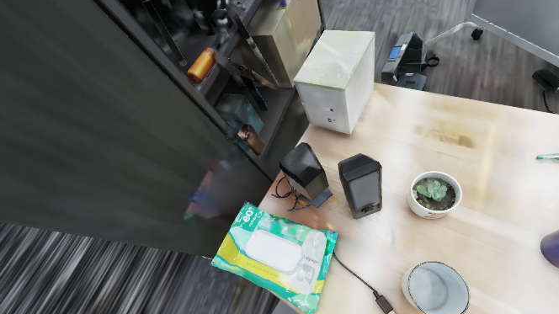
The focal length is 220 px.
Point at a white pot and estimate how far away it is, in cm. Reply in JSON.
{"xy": [434, 201], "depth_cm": 40.8}
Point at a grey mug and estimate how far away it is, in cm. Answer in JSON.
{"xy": [423, 284], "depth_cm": 38.9}
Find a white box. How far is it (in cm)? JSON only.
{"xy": [329, 76], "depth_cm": 45.3}
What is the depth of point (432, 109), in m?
0.522
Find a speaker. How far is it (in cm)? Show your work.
Position in the image: (359, 193)
Edges: (343, 191), (382, 178)
Size in pixels = sqrt((382 - 343)**2 + (191 - 178)**2) = 41 px
Real size ~ 6.6 cm
Depth = focal length * real size / size in pixels = 220 * 6.6 / 41 = 35.4 cm
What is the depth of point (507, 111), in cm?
46.9
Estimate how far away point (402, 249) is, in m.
0.426
